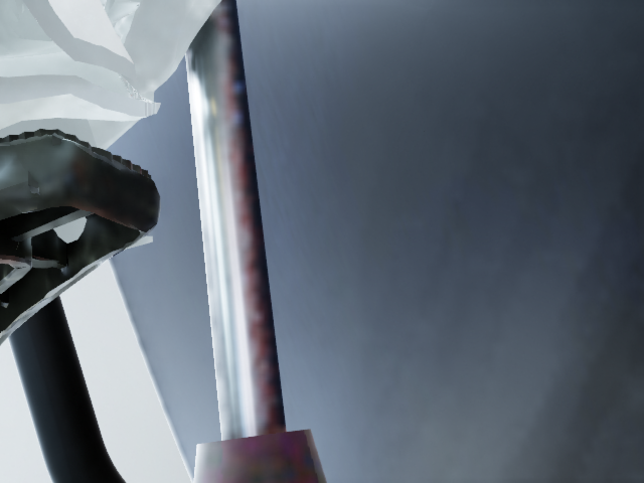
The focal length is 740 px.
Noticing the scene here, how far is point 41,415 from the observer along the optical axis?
434 mm

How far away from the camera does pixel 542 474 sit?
224 mm

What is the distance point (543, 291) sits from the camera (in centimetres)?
21.0

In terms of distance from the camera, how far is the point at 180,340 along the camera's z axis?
1.149 ft

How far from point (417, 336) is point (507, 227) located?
0.173 ft

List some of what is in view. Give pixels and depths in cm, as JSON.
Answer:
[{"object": "selector pin", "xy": [223, 97], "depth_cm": 9.8}]

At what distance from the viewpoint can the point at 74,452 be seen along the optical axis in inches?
17.04

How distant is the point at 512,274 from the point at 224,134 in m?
0.14

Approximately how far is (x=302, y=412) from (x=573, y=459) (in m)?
0.12

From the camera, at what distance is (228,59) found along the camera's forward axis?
10.0cm

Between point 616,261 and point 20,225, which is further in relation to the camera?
point 616,261

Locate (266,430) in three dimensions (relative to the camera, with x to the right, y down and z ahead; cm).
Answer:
(-0.7, 2.2, 8.8)

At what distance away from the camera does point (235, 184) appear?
95 mm

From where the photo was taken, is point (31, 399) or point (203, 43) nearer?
point (203, 43)

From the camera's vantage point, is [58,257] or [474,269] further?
[474,269]

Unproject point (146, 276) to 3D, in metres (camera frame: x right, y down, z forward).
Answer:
(-0.086, 0.017, 0.361)

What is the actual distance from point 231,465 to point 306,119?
19.1 centimetres

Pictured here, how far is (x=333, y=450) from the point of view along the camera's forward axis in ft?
0.95
